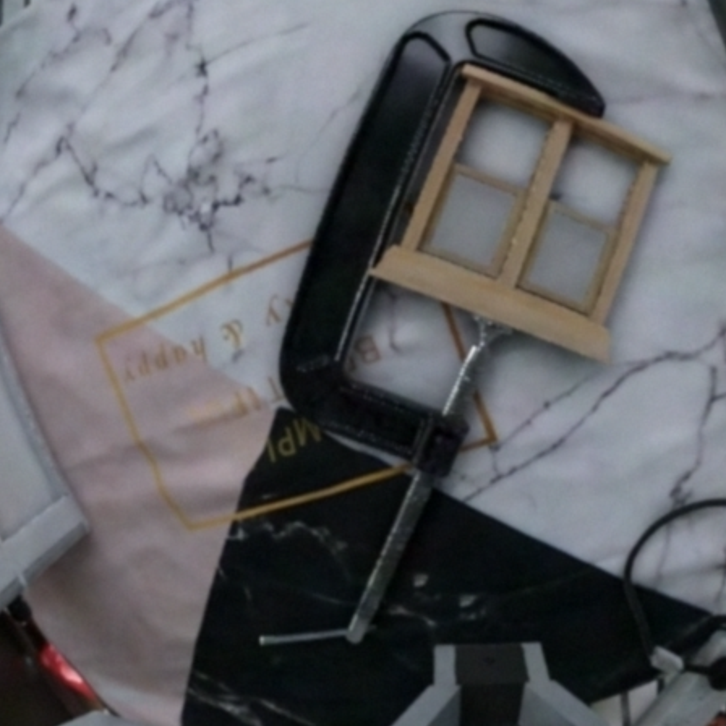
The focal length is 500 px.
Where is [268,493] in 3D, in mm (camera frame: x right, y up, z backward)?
(-72, -96, -359)

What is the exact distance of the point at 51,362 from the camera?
36.8 cm

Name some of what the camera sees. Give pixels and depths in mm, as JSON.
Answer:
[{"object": "wooden window", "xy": [512, 239], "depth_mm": 289}, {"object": "power cable", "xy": [699, 503], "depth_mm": 297}]

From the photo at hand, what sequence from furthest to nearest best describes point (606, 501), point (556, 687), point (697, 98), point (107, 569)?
point (107, 569) → point (606, 501) → point (697, 98) → point (556, 687)

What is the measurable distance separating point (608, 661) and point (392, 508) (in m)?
0.26

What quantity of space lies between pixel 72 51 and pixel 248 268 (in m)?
0.26

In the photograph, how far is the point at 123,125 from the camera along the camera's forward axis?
1.048 ft

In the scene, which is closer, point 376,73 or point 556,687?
point 556,687

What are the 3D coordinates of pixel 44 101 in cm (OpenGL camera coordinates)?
(-27.6, 21.6, -32.4)

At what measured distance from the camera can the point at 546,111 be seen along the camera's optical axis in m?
0.27

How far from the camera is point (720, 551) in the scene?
31.4 centimetres

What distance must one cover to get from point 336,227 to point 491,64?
0.14m

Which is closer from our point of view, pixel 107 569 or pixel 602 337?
pixel 602 337

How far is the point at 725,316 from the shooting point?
284 millimetres

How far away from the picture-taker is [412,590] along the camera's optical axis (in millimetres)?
365

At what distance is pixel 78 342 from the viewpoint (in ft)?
1.19

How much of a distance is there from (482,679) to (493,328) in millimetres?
215

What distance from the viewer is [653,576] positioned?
1.076ft
